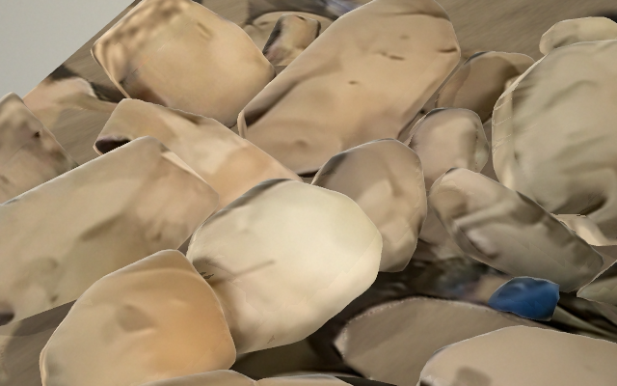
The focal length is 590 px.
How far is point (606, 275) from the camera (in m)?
0.409
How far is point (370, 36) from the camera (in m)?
0.599
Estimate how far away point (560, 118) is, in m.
0.456
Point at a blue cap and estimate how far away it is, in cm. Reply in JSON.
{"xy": [518, 291], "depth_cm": 42.0}
